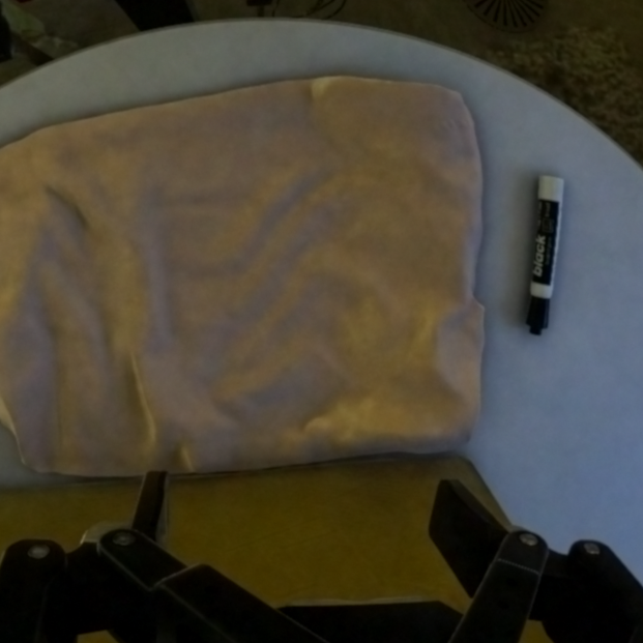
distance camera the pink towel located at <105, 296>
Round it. About 0.36 m.
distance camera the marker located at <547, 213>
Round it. About 0.37 m.
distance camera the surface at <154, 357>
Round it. About 0.37 m.
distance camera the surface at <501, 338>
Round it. About 0.41 m.
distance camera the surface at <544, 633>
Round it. About 0.23 m.
